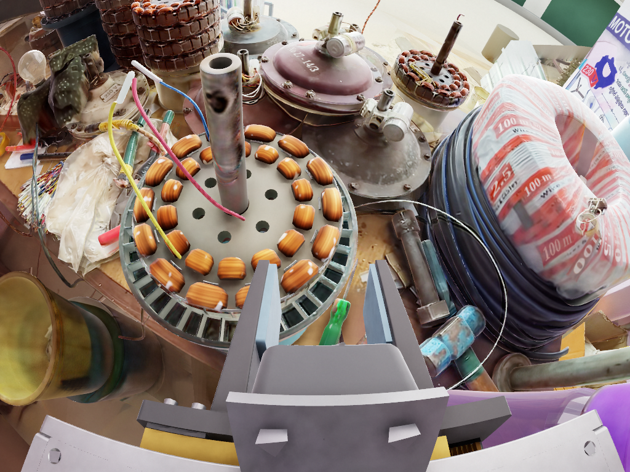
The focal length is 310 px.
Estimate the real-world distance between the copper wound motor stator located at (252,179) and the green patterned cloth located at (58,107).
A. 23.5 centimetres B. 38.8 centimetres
B.
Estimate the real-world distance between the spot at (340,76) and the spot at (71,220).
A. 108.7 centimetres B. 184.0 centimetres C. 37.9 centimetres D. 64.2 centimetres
C.
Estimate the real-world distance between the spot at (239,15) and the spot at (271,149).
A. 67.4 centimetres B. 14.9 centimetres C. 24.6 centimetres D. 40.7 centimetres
D.
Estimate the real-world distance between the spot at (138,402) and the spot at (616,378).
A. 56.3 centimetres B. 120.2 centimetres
B.
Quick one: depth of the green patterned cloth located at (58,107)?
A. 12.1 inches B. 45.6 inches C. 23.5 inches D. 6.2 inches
A.
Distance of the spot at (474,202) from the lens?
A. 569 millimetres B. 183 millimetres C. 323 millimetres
C.
